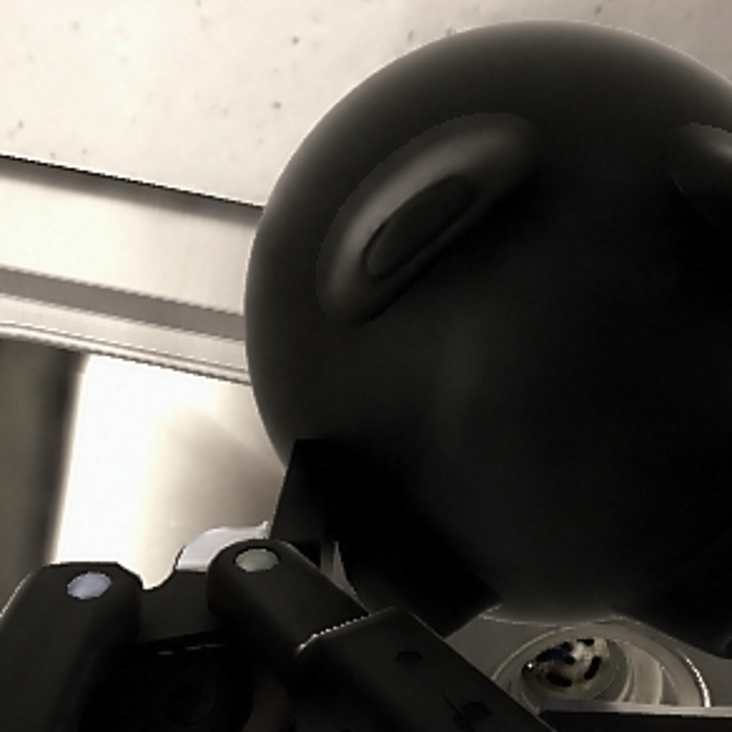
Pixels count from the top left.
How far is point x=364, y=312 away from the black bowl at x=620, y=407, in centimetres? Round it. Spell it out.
four centimetres
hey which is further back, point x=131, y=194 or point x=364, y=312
point x=131, y=194
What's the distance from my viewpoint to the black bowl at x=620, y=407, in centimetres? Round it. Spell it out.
fourteen centimetres
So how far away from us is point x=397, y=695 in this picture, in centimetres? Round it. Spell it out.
nine centimetres
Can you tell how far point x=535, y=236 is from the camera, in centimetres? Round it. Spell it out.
fourteen centimetres
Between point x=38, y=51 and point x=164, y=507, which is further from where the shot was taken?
point x=164, y=507
